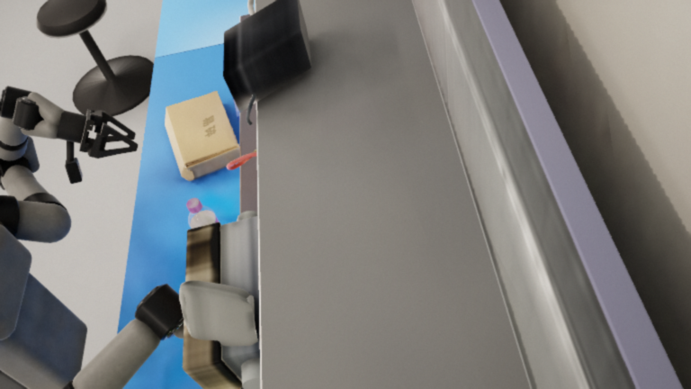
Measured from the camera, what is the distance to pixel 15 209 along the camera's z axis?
48.12 inches

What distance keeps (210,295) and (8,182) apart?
2.968 ft

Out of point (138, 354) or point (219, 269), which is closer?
point (219, 269)

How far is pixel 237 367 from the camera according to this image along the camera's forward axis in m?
0.741

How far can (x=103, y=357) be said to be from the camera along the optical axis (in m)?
0.850

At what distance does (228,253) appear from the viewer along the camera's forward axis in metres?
0.811

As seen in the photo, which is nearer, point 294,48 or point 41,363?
point 294,48

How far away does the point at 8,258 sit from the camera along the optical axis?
3.732 ft

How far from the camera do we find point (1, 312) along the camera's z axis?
108.7cm

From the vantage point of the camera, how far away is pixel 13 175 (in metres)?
1.404

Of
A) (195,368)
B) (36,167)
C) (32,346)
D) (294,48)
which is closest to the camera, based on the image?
(195,368)

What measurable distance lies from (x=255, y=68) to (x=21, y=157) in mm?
947

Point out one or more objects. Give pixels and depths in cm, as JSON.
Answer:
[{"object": "brown cardboard box", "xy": [193, 121], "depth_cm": 172.8}]

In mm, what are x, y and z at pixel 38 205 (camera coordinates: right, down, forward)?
(-631, 23, 1264)

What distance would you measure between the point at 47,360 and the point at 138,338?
1.717ft

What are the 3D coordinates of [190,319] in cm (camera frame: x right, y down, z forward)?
(-18.6, 15.0, 74.0)

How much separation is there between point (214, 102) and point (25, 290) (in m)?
0.759

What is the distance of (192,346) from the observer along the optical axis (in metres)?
0.733
